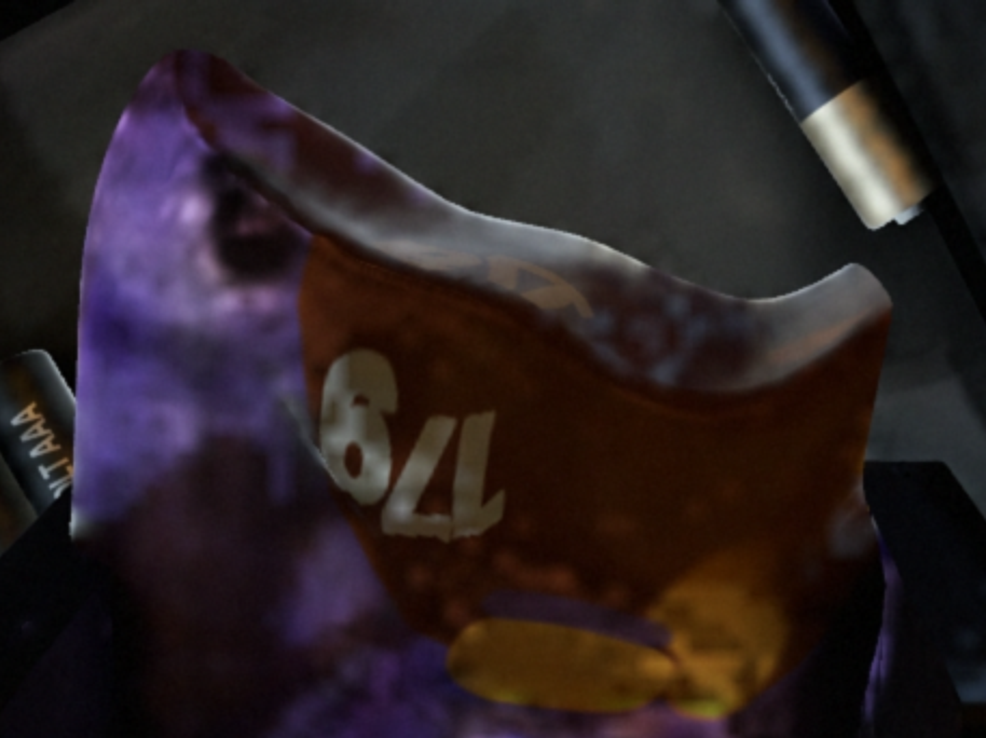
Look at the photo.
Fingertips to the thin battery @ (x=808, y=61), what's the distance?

80 millimetres.

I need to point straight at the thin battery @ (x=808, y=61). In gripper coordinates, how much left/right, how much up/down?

29 millimetres to the right and 31 millimetres up.

